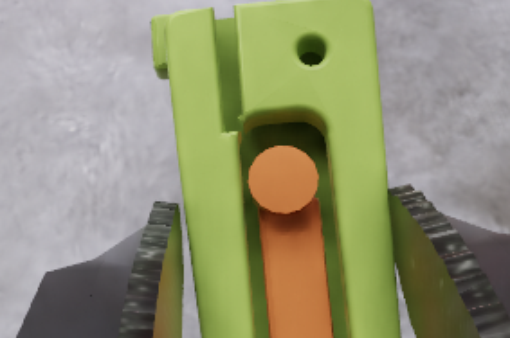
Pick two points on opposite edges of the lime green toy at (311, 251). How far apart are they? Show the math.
Real size ≈ 2.8 cm
Edges: (191, 262), (392, 245)
Apparent size = √((392 − 191)² + (262 − 245)²) = 202 px
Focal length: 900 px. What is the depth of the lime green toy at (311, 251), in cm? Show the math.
Depth = focal length × real size ÷ apparent size = 900 × 2.8 ÷ 202 = 12.5 cm
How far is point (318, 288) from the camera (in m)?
0.13
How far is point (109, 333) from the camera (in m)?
0.09
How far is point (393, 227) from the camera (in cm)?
12.4
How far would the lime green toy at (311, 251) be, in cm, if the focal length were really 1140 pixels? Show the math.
Depth = focal length × real size ÷ apparent size = 1140 × 2.8 ÷ 202 = 15.8 cm
